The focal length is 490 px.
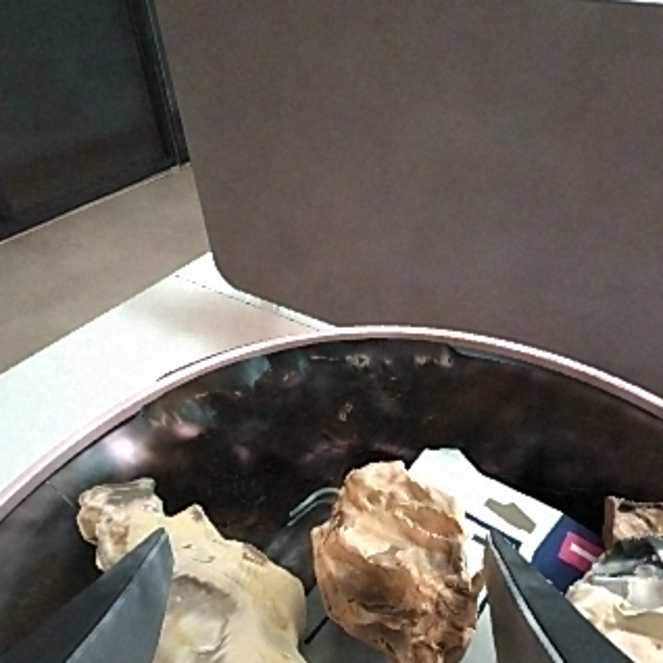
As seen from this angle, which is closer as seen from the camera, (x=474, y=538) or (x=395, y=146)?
(x=474, y=538)

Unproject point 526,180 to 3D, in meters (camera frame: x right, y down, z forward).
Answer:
(0.154, -0.111, 0.398)

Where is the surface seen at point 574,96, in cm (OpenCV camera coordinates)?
(16.8, -15.3, 35.6)

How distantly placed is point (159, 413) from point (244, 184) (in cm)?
44.7

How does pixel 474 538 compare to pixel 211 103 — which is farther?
pixel 211 103

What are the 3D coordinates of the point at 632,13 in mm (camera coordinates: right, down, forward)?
(183, -184, 321)

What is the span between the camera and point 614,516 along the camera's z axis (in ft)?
0.463

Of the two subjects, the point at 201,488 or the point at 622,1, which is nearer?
the point at 201,488

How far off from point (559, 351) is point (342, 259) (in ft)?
0.794

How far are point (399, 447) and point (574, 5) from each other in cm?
31.0

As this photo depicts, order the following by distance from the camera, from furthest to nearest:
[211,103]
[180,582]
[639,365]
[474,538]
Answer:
1. [211,103]
2. [639,365]
3. [474,538]
4. [180,582]

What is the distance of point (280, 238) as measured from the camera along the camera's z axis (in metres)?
0.584

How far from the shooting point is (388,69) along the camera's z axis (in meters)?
0.423

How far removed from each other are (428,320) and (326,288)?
0.426 feet

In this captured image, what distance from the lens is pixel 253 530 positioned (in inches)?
8.06

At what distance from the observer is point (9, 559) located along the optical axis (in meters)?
0.128

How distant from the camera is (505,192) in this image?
1.352 feet

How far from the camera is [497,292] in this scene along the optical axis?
0.457m

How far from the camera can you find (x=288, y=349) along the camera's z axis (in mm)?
185

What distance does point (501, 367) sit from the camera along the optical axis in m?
0.179

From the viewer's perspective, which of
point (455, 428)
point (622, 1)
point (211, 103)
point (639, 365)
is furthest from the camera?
point (211, 103)

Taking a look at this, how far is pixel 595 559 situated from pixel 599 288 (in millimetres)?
301

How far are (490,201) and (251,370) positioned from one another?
12.46 inches
